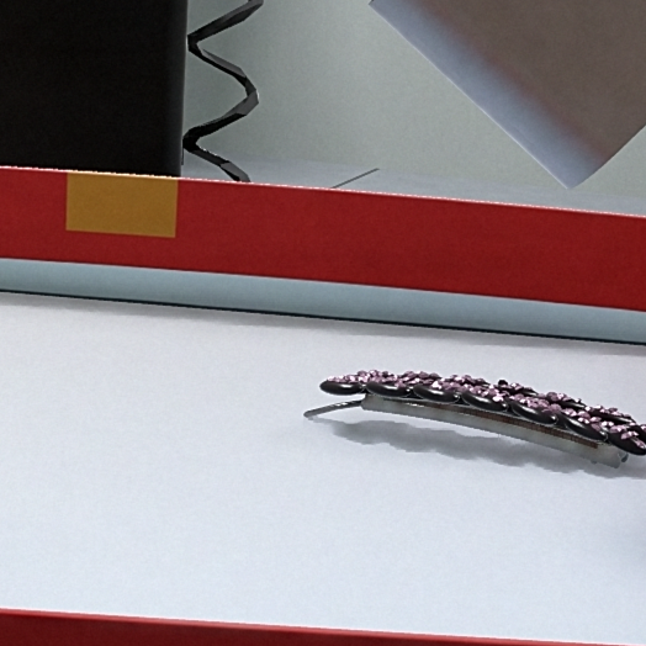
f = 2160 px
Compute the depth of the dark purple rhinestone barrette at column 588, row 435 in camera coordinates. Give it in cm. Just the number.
38.0
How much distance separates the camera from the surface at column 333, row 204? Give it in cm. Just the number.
48.1
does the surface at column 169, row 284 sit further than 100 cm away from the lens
Nope.
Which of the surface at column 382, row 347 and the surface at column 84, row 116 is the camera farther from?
surface at column 84, row 116
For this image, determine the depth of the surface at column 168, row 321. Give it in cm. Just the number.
47.4
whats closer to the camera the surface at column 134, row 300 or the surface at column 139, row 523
surface at column 139, row 523
